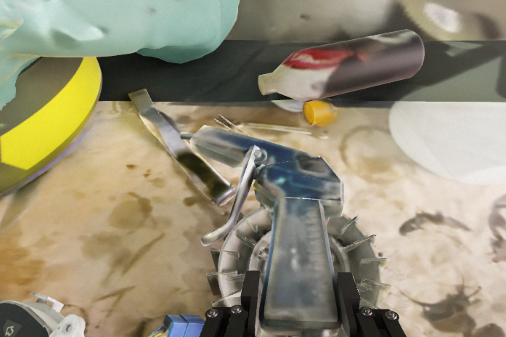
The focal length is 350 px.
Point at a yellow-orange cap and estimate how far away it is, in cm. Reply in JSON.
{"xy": [317, 110], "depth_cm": 42.2}
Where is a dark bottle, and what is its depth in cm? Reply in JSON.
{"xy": [315, 74], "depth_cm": 41.9}
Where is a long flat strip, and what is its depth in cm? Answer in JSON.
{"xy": [206, 176], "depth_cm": 38.1}
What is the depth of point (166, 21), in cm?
34.5
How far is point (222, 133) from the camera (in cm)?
24.0
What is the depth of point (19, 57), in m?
0.274
